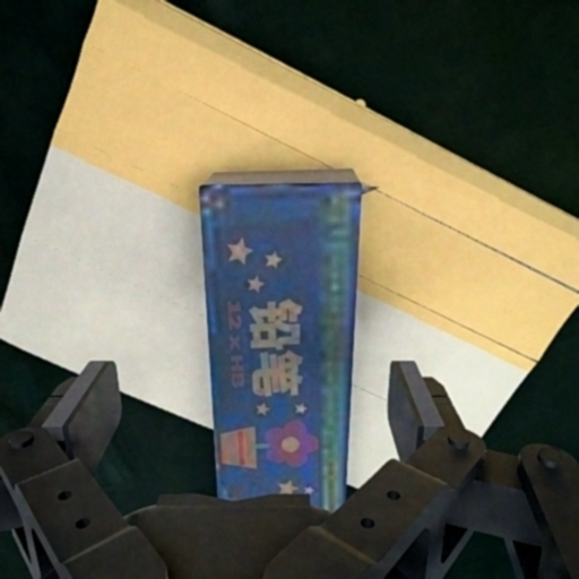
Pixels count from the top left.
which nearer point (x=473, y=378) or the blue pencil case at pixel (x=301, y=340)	The blue pencil case at pixel (x=301, y=340)
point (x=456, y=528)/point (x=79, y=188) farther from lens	Point (x=79, y=188)
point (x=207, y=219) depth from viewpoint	7 inches
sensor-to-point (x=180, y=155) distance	8 inches
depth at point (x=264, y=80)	7 inches
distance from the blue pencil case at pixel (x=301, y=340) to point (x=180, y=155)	3 inches
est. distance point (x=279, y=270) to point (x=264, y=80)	3 inches
